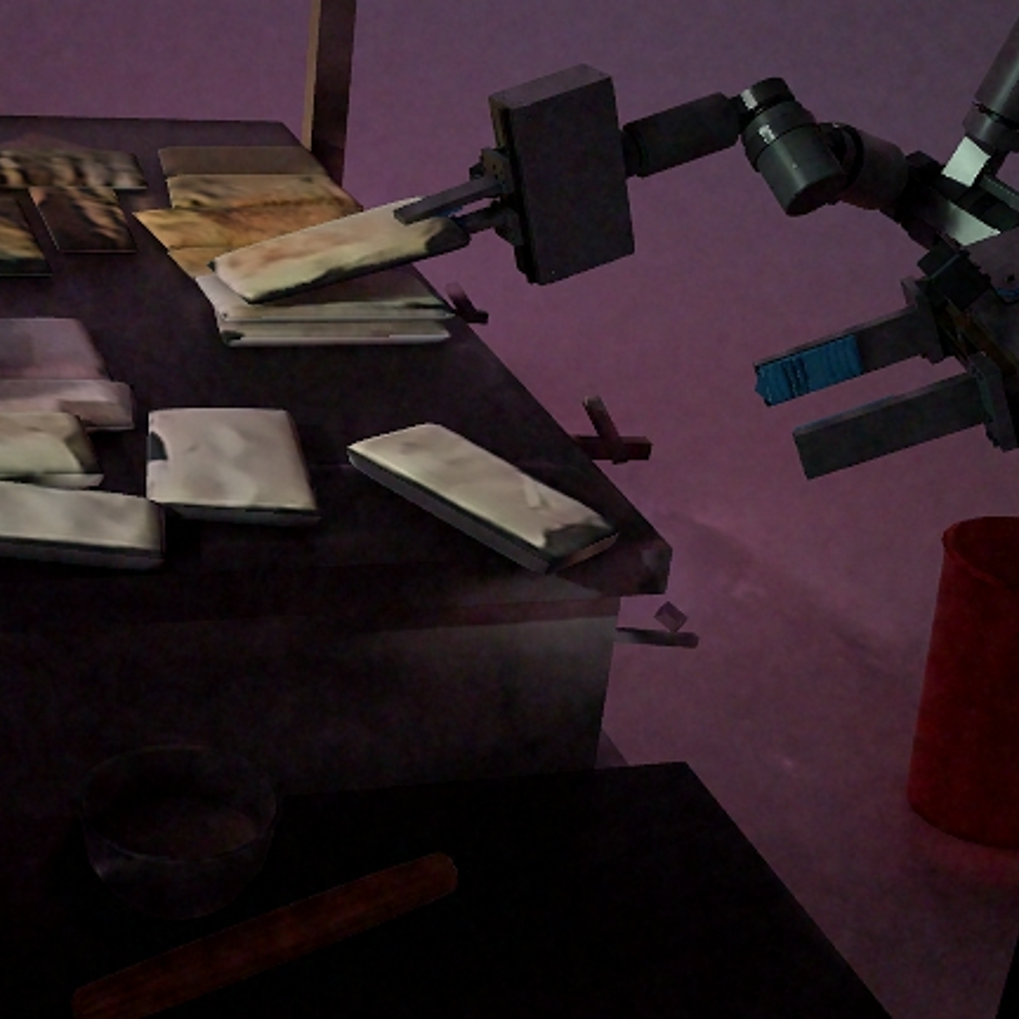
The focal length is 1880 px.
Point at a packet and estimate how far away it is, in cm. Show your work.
Position in the image: (321, 246)
Edge pixels: (224, 282), (452, 219)
Span in the image = sqrt((452 - 224)^2 + (282 - 219)^2) = 237 px
Real span: about 17.3 cm
Depth = focal length * real span / span in the image = 1880 * 17.3 / 237 = 137.2 cm
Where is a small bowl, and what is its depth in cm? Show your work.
Position in the image: (173, 826)
Edge pixels: (83, 831), (273, 831)
Span in the image = 273 - 83 = 190 px
Real span: about 9.7 cm
Depth = focal length * real span / span in the image = 1880 * 9.7 / 190 = 96.0 cm
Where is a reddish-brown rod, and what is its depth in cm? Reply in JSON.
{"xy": [135, 989], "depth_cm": 89.2}
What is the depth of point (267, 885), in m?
1.013
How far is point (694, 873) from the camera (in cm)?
106.0
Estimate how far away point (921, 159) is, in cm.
163.4
